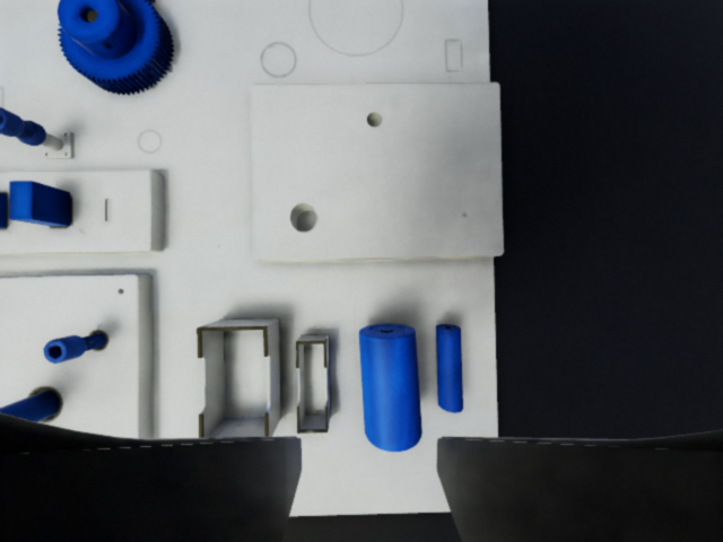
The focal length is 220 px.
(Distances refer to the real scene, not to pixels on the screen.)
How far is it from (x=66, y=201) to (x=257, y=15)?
168mm

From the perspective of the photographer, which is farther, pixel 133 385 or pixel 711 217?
pixel 711 217

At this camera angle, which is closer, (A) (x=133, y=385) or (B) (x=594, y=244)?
(A) (x=133, y=385)

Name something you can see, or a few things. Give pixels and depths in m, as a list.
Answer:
- large blue cylinder [390, 374]: 0.109 m
- thin blue cylinder [449, 402]: 0.128 m
- blue screw [72, 343]: 0.115 m

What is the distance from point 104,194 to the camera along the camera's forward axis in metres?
0.13

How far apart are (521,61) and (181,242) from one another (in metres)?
0.26

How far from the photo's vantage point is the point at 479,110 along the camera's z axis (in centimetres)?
13.0

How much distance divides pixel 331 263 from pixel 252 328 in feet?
0.19

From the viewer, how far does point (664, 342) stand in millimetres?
150

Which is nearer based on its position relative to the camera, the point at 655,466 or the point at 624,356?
the point at 655,466

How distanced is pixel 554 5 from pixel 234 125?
0.784 ft

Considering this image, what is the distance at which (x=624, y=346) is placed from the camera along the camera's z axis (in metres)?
0.15

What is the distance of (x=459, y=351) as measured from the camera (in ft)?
0.42

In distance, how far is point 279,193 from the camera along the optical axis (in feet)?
0.42

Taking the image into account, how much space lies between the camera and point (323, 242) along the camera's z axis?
128 millimetres

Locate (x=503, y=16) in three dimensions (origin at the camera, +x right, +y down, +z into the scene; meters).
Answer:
(0.100, -0.180, 0.152)

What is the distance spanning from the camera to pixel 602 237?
15.0 cm

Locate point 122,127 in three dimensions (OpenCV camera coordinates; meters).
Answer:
(-0.157, -0.094, 0.141)
